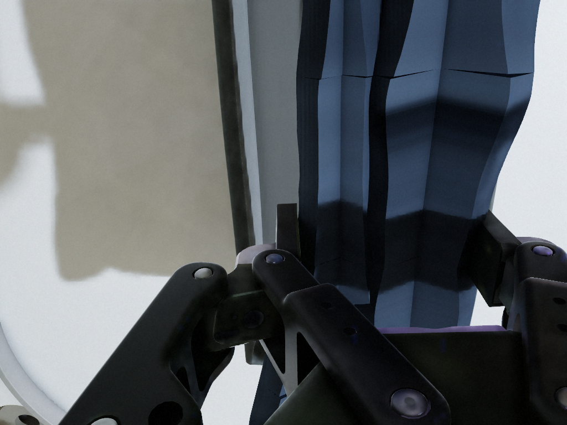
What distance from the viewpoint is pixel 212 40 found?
335 mm

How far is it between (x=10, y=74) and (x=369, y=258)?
0.34m

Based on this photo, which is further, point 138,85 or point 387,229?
point 138,85

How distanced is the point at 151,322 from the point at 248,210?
0.20m

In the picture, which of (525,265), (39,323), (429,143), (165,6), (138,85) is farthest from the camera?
(39,323)

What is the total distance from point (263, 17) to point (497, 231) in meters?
0.25

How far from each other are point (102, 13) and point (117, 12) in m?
0.01

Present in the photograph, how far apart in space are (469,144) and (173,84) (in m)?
0.27

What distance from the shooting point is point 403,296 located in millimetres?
159

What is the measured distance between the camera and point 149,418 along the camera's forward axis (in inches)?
2.94

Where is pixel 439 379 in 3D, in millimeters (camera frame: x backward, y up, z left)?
(-82, -31, -29)

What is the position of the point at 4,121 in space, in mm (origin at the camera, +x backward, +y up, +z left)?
(-363, 74, 227)

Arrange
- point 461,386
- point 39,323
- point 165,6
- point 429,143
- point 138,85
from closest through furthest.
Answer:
point 461,386, point 429,143, point 165,6, point 138,85, point 39,323

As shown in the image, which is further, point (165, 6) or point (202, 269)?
point (165, 6)

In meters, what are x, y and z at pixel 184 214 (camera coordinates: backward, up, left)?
(-0.396, -0.002, 0.088)

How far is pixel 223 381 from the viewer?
0.48m

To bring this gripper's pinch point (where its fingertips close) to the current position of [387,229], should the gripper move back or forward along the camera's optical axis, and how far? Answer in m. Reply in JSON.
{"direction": "back", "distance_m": 0.029}

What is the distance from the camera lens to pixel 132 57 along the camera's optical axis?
34.1cm

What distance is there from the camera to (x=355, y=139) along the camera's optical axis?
5.14 inches

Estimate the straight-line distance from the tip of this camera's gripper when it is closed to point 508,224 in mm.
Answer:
280

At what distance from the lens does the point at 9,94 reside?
354mm

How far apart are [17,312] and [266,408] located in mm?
366

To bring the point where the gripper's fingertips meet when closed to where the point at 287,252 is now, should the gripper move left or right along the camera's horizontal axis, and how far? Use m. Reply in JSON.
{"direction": "left", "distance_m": 0.033}

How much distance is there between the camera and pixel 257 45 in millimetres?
332

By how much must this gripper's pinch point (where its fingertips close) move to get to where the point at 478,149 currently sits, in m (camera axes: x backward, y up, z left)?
(0.042, 0.021, -0.021)

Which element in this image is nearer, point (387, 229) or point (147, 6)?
point (387, 229)

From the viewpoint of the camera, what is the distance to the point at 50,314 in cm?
44.4
